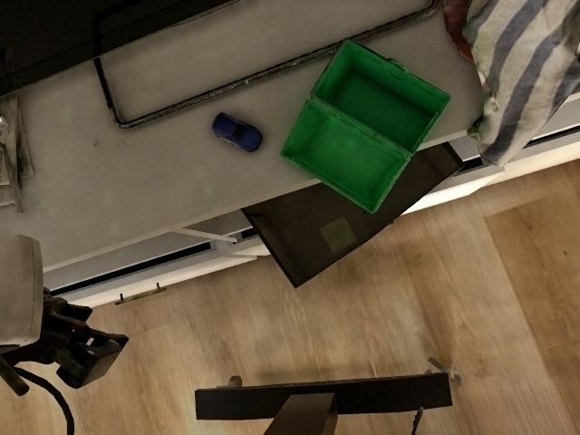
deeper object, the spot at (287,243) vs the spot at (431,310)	The spot at (431,310)
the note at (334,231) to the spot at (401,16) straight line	347 mm
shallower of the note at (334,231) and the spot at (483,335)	The note at (334,231)
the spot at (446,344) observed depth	1019 mm
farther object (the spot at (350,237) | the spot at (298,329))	The spot at (298,329)
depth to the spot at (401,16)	520 mm
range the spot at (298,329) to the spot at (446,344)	383 mm
